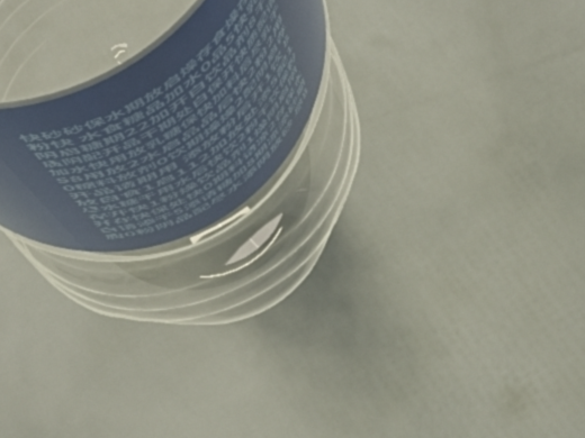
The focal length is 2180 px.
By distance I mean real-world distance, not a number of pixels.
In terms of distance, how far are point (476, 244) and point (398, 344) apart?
23mm

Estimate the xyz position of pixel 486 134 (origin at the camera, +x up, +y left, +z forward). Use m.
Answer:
(0.015, -0.035, 0.389)

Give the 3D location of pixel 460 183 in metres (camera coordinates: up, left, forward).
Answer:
(0.006, -0.030, 0.387)

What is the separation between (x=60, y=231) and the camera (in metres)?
0.300

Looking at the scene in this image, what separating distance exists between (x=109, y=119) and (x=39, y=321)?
0.467 feet

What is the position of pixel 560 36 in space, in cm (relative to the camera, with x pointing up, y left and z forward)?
(3.3, -4.8, 39.2)

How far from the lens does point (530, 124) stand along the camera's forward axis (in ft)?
1.274

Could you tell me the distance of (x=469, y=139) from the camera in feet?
1.276

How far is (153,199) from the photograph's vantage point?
28.8cm

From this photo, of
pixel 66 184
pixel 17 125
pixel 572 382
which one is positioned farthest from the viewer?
pixel 572 382

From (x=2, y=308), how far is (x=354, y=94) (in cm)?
7.4

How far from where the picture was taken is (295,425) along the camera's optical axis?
0.380 metres

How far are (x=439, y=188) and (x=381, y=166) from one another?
0.036 ft

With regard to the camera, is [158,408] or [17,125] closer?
[17,125]

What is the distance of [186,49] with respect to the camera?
0.812 ft

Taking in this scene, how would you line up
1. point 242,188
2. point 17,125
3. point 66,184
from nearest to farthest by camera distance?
point 17,125 < point 66,184 < point 242,188

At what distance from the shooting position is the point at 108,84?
24.2 cm

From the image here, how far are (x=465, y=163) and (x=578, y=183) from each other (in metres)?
0.020

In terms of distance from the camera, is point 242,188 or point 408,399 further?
point 408,399

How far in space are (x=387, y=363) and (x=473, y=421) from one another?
1.8 centimetres

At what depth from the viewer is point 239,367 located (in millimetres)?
384

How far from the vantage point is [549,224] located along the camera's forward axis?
1.259 ft

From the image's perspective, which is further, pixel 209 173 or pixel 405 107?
pixel 405 107
